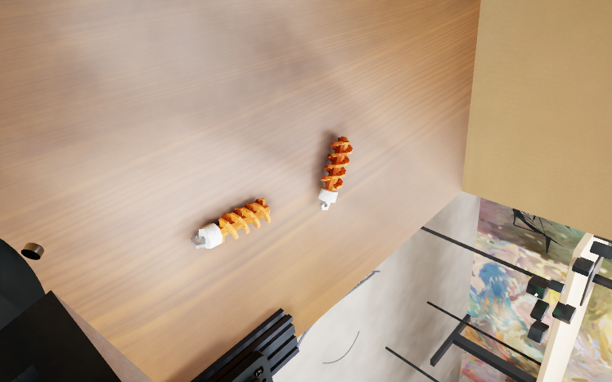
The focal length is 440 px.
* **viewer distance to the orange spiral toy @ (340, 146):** 44 cm
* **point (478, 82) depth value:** 63 cm
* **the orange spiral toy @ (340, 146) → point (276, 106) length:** 9 cm
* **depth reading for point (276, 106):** 38 cm
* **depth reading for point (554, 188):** 62 cm
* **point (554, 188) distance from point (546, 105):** 12 cm
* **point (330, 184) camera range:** 45 cm
